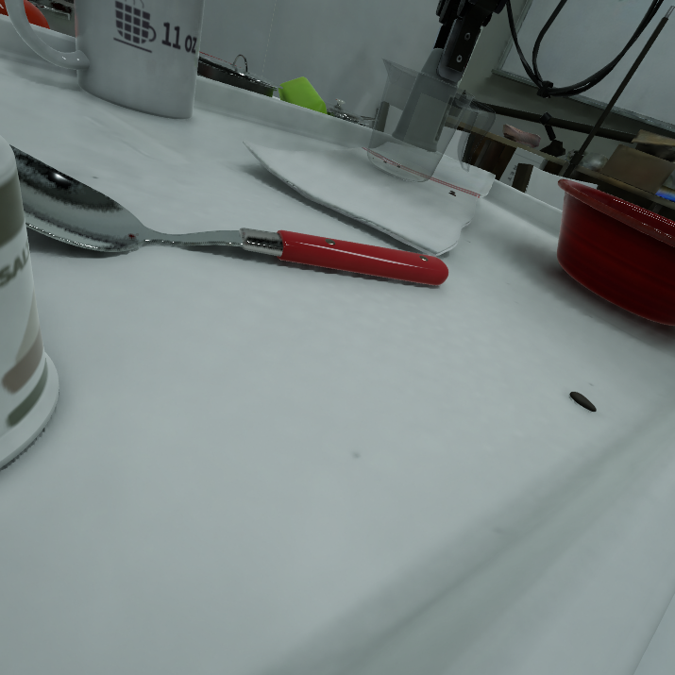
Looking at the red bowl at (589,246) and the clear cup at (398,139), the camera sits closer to the red bowl.
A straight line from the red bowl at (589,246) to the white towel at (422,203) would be 120 mm long.
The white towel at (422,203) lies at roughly 303 mm from the camera.
